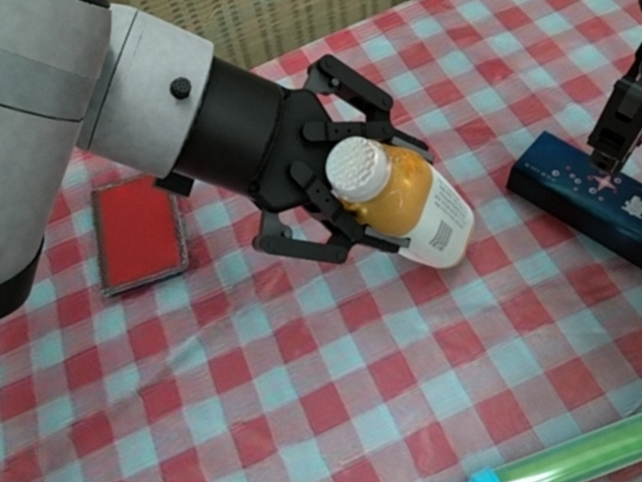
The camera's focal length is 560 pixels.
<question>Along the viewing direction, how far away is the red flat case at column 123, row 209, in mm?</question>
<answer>554 mm, roughly.</answer>
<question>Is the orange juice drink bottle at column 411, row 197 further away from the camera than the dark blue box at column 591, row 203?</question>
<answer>no</answer>
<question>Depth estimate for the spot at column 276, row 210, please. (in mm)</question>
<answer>Approximately 355 mm.</answer>
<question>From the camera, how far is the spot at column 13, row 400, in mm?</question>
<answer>That's 487 mm.</answer>
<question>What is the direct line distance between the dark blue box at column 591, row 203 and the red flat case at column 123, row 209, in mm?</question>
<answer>Straight line: 428 mm.</answer>
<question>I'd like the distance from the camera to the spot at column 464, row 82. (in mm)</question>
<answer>About 605 mm.</answer>
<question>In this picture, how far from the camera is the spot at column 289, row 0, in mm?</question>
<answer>Close to 911 mm.</answer>
